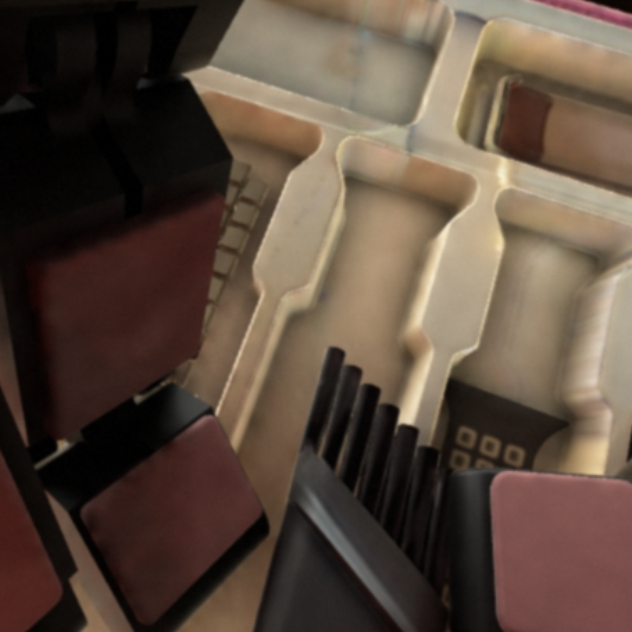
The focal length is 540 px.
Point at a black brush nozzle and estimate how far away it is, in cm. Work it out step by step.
Pixel: (372, 567)
Edges: (284, 512), (448, 554)
Span in the image = sqrt((448 - 284)^2 + (554 - 512)^2) = 169 px
Actual span ≈ 2.7 cm
Distance = focal length * actual span / span in the image = 540 * 2.7 / 169 = 8.6 cm
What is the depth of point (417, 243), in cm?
15.7
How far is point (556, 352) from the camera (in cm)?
14.7
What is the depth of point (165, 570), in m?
0.075
